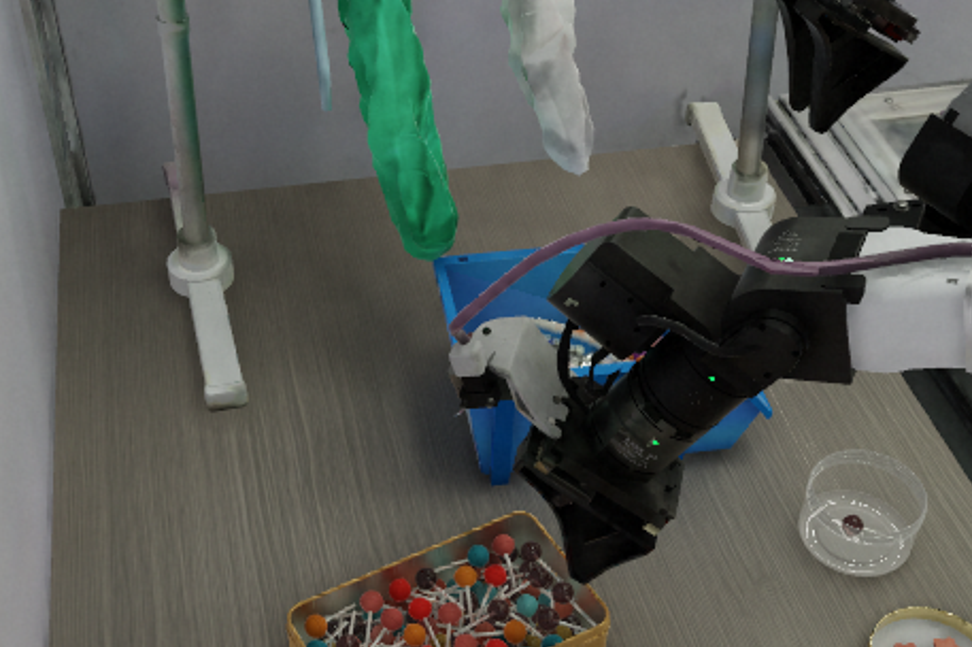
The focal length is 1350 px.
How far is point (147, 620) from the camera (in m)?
0.95
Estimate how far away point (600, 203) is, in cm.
131.9
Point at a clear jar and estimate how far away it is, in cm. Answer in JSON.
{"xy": [839, 543], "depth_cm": 96.2}
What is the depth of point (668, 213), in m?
1.30
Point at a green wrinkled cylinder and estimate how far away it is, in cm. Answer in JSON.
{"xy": [375, 47], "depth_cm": 96.9}
